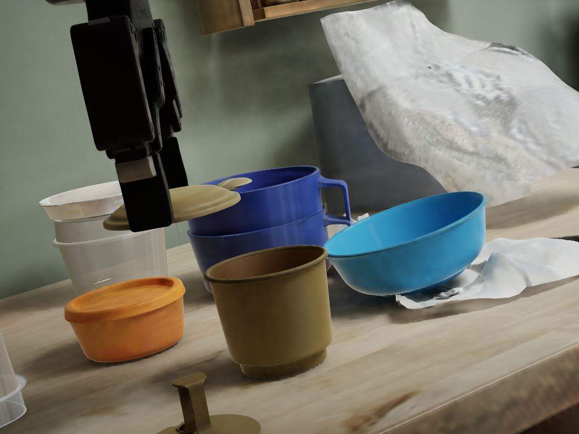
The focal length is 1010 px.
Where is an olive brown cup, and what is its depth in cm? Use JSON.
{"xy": [268, 296], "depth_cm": 53.8}
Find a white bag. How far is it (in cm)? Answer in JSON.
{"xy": [508, 99], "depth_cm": 86.8}
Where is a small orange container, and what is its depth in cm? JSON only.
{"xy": [130, 343], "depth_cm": 63.1}
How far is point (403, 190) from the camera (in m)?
0.975
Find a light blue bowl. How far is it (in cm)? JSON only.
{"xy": [436, 251], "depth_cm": 62.5}
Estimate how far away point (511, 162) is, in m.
0.809
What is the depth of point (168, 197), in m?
0.501
